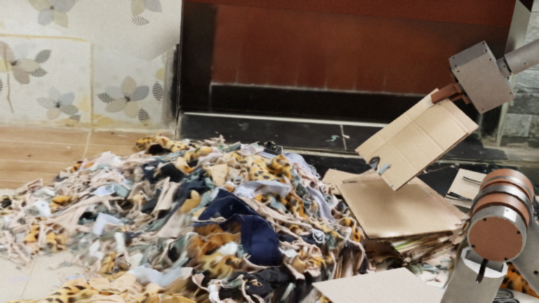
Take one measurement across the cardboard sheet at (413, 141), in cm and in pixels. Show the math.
Actual size: about 21.9 cm
Opposite edges: (375, 170), (458, 107)
Apparent size = sqrt((458 - 375)^2 + (170 - 107)^2) = 104 px
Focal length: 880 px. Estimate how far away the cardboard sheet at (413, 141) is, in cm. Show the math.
Distance from the camera = focal length * actual size / apparent size = 880 * 21.9 / 104 = 185.3 cm
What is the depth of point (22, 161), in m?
2.11
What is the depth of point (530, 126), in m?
2.35
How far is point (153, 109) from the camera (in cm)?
228.1
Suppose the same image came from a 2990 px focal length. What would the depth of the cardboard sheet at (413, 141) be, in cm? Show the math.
Distance from the camera = focal length * actual size / apparent size = 2990 * 21.9 / 104 = 629.6 cm
